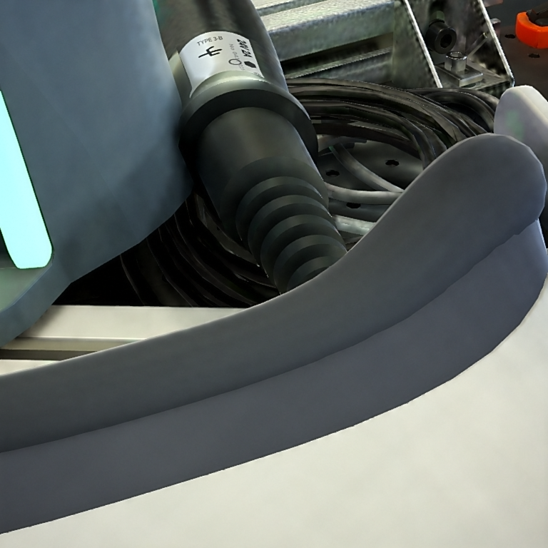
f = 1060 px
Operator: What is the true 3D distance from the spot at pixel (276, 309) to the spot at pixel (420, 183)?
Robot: 3.7 centimetres
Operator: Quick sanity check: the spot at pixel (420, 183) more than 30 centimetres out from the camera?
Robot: no
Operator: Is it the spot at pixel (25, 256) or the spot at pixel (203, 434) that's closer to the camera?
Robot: the spot at pixel (203, 434)
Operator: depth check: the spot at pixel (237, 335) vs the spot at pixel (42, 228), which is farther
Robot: the spot at pixel (42, 228)
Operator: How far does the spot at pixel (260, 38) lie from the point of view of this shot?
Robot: 36.2 centimetres
